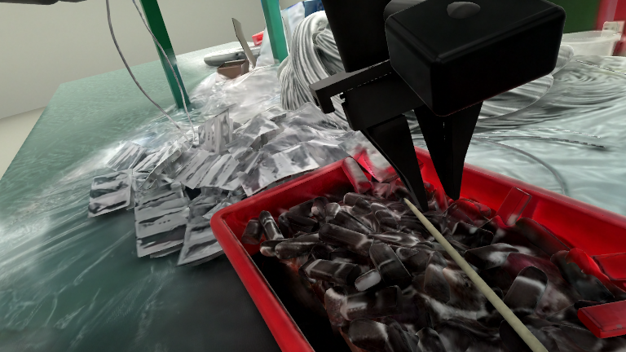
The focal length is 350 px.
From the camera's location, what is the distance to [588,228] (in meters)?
0.27

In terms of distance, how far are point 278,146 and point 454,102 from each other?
0.36 meters

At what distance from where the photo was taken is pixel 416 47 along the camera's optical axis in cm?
11.1

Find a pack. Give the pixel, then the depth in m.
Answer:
(160, 218), 0.433 m

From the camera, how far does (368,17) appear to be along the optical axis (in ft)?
0.57

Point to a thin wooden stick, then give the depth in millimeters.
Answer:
[531,340], 183 millimeters

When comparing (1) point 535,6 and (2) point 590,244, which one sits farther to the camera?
(2) point 590,244

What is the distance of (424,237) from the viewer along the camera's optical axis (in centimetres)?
31.5

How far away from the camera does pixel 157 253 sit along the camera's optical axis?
0.41 meters

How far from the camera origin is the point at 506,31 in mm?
100

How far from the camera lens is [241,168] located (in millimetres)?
431

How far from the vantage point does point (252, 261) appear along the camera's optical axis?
0.912 ft

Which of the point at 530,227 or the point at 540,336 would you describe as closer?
the point at 540,336

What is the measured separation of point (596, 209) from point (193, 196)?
45.5 centimetres

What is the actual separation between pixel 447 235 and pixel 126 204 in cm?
44.3

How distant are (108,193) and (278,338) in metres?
0.44

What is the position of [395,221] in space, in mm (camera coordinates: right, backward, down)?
(81, -341, 44)

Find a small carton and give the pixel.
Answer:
(233, 67)

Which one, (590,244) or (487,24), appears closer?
(487,24)

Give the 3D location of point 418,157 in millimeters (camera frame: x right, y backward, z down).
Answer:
(122, -404, -21)
